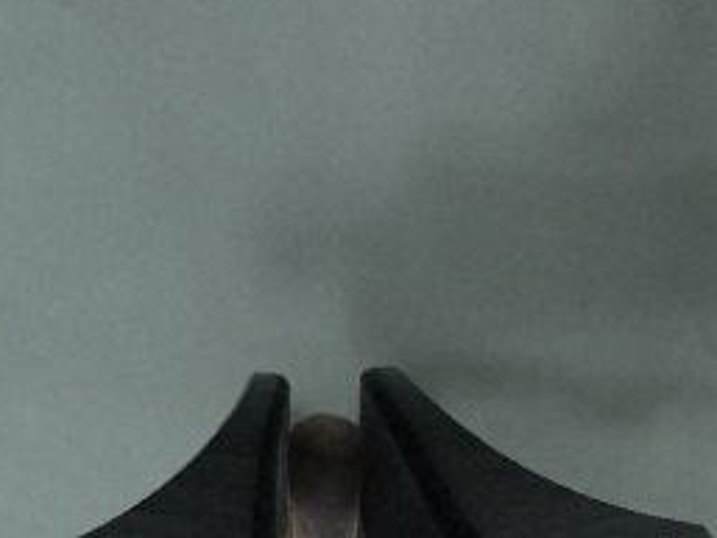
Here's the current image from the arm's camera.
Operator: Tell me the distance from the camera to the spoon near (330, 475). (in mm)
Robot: Approximately 98 mm.
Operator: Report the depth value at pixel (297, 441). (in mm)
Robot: Approximately 99 mm.
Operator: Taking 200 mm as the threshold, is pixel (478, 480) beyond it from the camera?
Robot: No.
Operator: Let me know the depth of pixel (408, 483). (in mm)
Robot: Approximately 77 mm.
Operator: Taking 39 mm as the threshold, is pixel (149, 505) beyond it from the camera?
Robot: Yes.
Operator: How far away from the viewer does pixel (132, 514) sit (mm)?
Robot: Approximately 60 mm.
